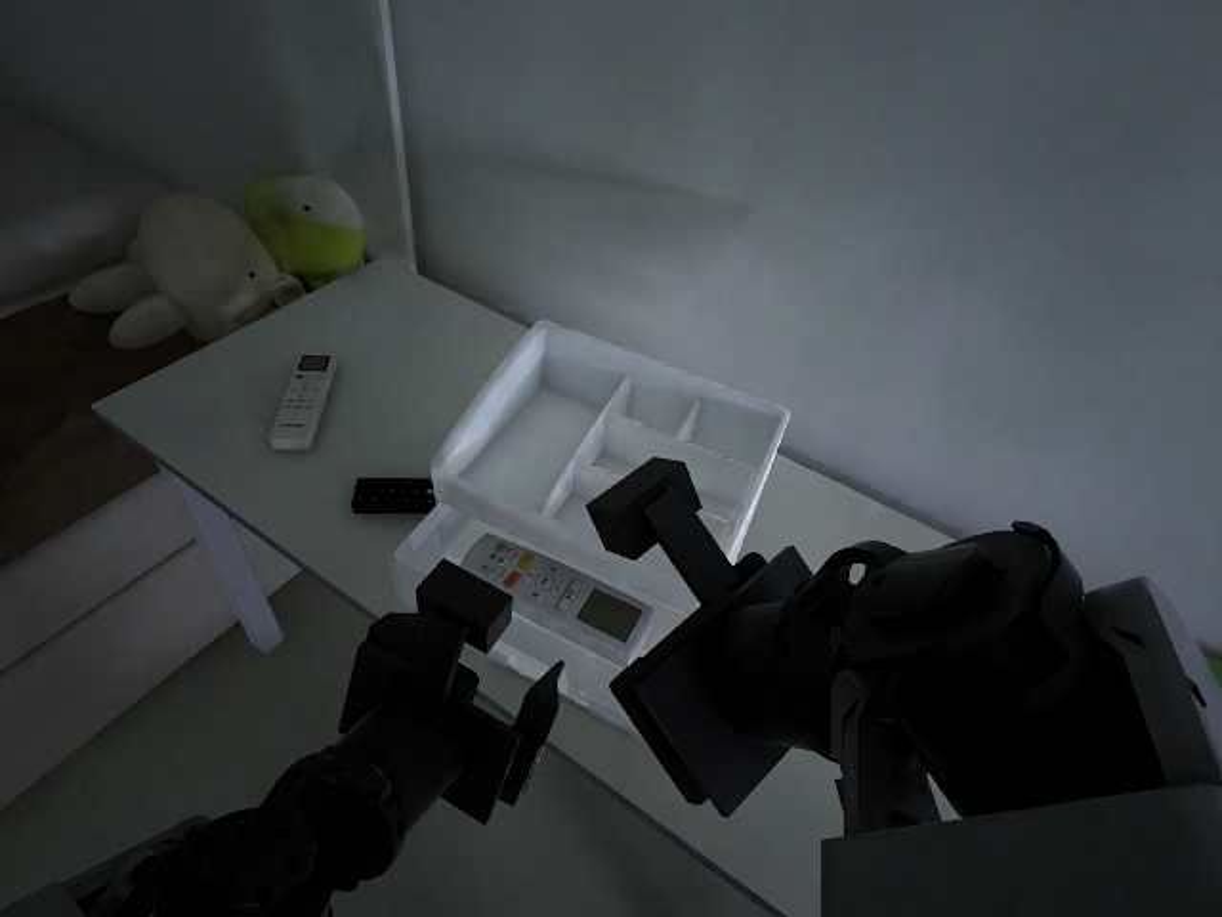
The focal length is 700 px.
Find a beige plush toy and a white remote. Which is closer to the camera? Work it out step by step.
Beige plush toy: at (188, 281), depth ≈ 98.3 cm
White remote: at (308, 398), depth ≈ 84.5 cm
Depths: 84.5 < 98.3
Closer to the camera: white remote
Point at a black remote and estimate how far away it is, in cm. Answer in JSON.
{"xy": [379, 490], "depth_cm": 75.8}
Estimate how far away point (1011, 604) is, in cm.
17.0
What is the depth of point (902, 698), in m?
0.178
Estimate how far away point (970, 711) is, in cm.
17.0
